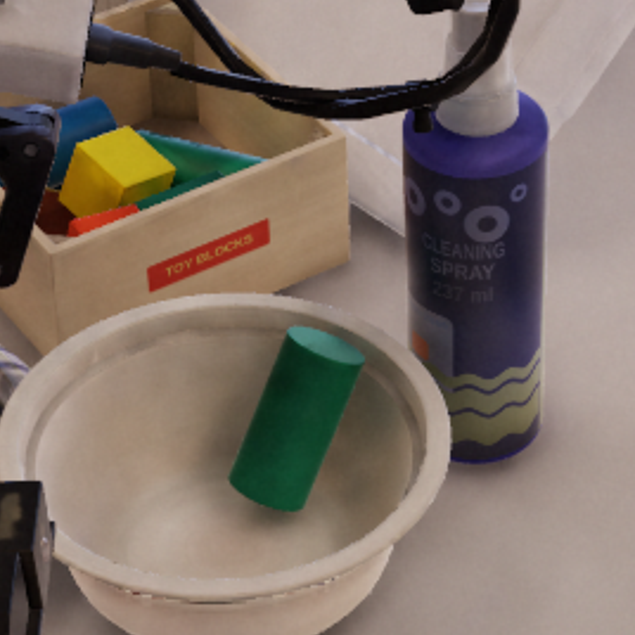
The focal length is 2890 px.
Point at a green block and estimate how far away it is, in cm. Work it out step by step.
Position in the image: (287, 477)
Edge pixels: (261, 504), (330, 334)
Apparent size = sqrt((330 - 261)^2 + (504 - 334)^2) = 183 px
Real size: about 6.5 cm
Depth = focal length * real size / apparent size = 2890 * 6.5 / 183 = 102.7 cm
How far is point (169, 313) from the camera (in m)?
1.033
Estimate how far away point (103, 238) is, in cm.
106.8
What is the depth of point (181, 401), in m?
1.047
